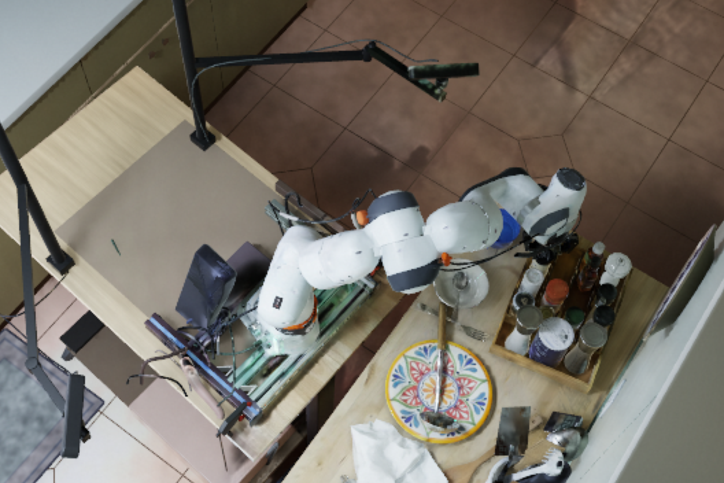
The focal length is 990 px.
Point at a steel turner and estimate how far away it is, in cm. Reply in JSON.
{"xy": [513, 420], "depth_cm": 219.7}
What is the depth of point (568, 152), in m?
3.948
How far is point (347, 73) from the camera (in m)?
4.131
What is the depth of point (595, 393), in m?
2.492
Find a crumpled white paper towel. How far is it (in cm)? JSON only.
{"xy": [390, 464], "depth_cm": 237.8}
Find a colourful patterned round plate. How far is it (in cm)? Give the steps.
Location: (466, 386)
Opposite edges: (385, 391), (492, 391)
Size in pixels = 492 − 385 = 107 px
True size ≈ 26.7 cm
Depth = focal length × true size ÷ size in pixels = 990 × 26.7 ÷ 107 = 247.0 cm
